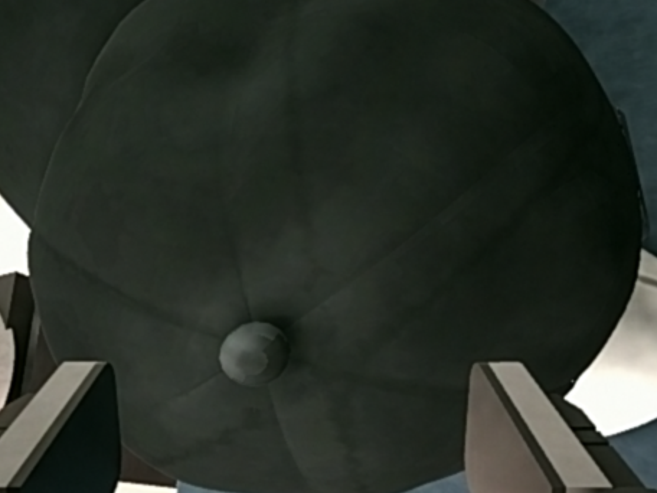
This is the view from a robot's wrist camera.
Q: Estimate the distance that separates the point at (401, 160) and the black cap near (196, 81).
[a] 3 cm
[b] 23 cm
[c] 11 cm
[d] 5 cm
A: [d] 5 cm
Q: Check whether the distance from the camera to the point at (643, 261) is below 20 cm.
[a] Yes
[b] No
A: [b] No
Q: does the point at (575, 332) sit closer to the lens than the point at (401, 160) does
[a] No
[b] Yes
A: [a] No
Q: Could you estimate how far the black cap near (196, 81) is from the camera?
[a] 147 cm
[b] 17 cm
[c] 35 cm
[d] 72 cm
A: [b] 17 cm
